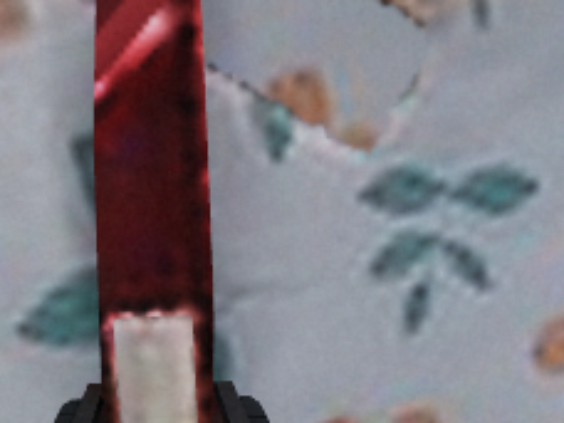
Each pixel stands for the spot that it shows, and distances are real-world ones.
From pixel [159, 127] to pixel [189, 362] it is 2.5 inches.
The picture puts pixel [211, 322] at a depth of 5.1 inches.
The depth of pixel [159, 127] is 4.9 inches.
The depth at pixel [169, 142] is 4.9 inches.
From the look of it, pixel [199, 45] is 5.0 inches from the camera.
